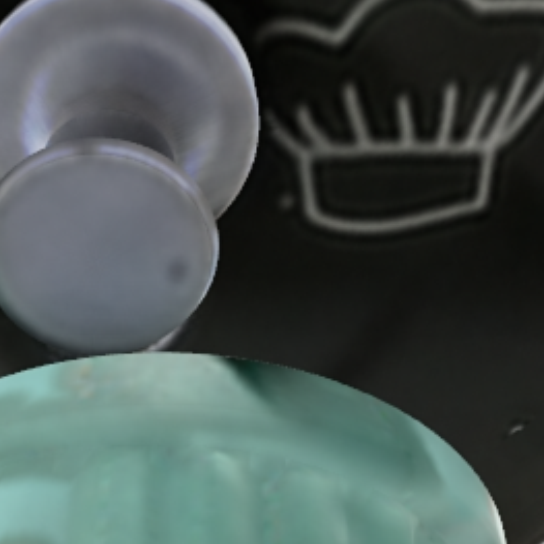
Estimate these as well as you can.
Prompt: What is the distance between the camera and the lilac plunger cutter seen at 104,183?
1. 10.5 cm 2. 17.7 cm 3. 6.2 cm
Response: 1

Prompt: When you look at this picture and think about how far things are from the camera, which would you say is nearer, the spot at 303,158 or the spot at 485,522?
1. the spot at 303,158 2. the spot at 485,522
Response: 2

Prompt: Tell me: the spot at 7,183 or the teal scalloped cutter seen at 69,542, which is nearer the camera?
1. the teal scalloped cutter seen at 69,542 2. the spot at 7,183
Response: 1

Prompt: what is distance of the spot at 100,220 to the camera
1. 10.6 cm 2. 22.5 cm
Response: 1

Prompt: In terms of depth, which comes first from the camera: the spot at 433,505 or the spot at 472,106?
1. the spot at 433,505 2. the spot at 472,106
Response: 1

